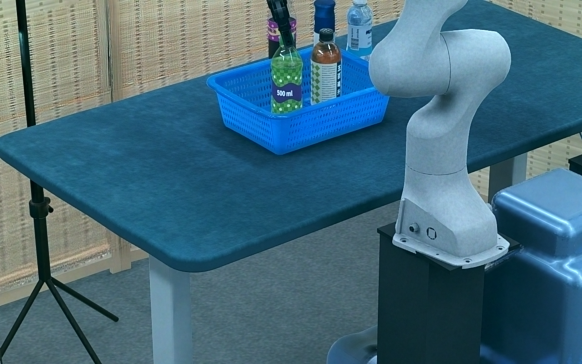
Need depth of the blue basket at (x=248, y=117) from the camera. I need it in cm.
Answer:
338 cm
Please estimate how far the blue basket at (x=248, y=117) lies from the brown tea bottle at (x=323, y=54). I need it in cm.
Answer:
21 cm
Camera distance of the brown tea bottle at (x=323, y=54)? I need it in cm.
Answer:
343 cm
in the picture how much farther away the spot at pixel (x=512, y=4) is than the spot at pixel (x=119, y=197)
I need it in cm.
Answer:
137 cm
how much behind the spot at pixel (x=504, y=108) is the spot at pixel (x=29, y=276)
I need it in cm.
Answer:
79 cm
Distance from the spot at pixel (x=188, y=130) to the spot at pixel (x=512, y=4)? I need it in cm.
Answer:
142 cm
